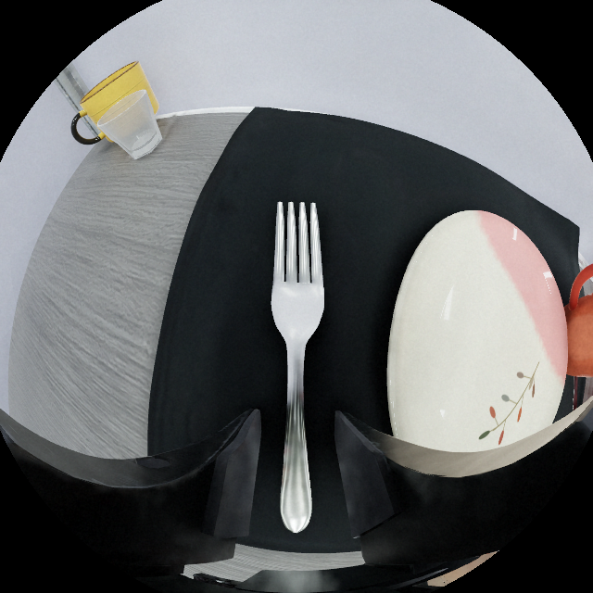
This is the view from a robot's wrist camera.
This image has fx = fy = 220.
Where along the depth axis is the translucent small cup @ <133, 109>, counting from the camera?

around 4.2 inches

Length of the straight line joining the silver fork @ <293, 296> and the spot at pixel <272, 354>?

around 1.3 inches

Which of these is closer to the viewer: the silver fork @ <293, 296> or the spot at pixel <159, 182>?

the silver fork @ <293, 296>

Where along the depth axis is the spot at pixel <312, 290>, counting from the camera?

around 4.7 inches

distance from camera to the spot at pixel <450, 236>?

around 4.6 inches

For this image, determine the depth of the spot at pixel <283, 321>.

around 4.3 inches

Tell me the distance between the translucent small cup @ <133, 109> and the spot at pixel <283, 321>.

around 8.5 inches

